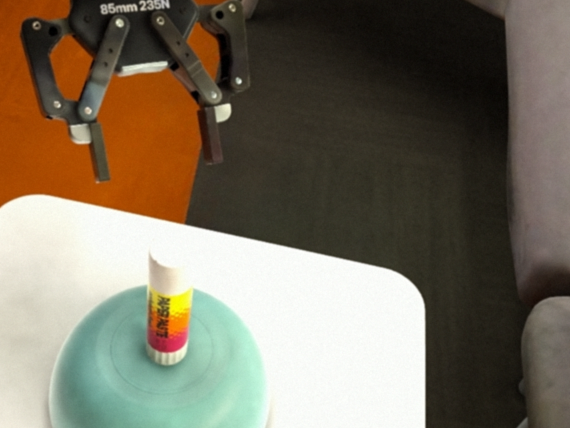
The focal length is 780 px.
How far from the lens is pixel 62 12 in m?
1.95

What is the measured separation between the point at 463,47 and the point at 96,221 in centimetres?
160.1

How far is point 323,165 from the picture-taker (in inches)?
67.92

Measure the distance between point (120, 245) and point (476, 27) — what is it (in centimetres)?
171.7

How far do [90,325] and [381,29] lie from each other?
5.551 feet

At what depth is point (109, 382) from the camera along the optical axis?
1.758ft

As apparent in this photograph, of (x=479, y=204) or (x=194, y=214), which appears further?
(x=479, y=204)

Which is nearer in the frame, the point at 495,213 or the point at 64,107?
the point at 64,107

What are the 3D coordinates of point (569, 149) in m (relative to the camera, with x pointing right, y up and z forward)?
(0.437, 0.099, 1.209)

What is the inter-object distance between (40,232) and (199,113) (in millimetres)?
254

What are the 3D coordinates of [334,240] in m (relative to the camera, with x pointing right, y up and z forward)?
(0.100, -0.055, 1.583)

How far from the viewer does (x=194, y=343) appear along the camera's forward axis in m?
0.57

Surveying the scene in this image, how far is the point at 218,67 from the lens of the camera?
74.71 inches

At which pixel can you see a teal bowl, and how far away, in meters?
[202, 404], 0.538 meters

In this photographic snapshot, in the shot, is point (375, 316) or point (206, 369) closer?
point (206, 369)

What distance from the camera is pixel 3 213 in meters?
0.71

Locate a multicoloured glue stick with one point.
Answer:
[166, 330]

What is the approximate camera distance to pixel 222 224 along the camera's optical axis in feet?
5.15

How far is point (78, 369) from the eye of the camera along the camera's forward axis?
1.796 ft
